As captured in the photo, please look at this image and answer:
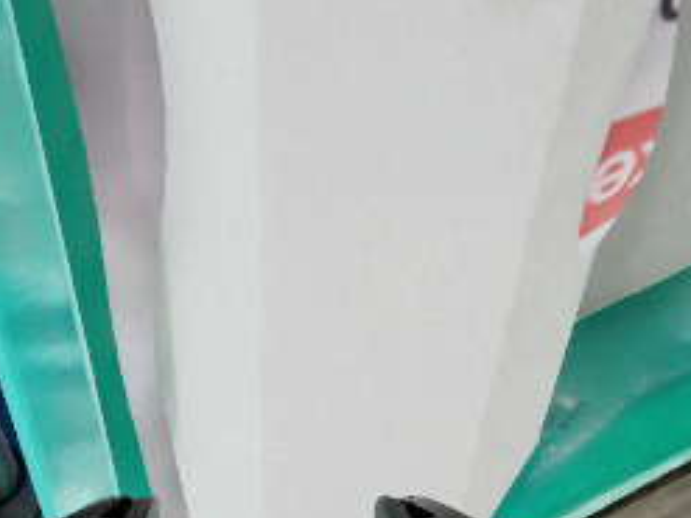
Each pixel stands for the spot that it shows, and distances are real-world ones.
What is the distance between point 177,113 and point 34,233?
0.027 meters

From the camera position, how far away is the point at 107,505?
0.112 meters

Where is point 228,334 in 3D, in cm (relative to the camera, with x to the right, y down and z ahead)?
(-2.0, 1.3, 18.9)

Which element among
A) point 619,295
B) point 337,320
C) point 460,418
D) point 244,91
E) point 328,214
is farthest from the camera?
point 619,295

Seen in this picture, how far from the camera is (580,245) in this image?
25.4cm

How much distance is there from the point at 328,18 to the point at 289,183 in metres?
0.027

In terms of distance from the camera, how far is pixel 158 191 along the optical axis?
0.576 feet

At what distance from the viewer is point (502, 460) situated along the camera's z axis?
29.6 cm

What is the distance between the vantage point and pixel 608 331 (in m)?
0.393

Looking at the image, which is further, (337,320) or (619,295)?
(619,295)

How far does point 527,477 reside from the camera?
1.169 feet

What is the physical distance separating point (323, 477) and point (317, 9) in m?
0.114

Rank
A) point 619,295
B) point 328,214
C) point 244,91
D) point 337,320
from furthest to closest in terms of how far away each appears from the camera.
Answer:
1. point 619,295
2. point 337,320
3. point 328,214
4. point 244,91

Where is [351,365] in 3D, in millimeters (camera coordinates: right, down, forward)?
(1, 19, 203)

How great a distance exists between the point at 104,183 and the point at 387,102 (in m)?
0.043

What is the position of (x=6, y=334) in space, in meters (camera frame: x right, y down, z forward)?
(-0.049, 0.011, 0.163)

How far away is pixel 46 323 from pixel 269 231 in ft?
0.118

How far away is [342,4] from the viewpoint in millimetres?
142

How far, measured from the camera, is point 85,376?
180 millimetres

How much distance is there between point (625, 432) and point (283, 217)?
235 millimetres

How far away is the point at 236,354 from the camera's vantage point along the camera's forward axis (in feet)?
0.627

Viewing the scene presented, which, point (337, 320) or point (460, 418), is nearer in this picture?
point (337, 320)
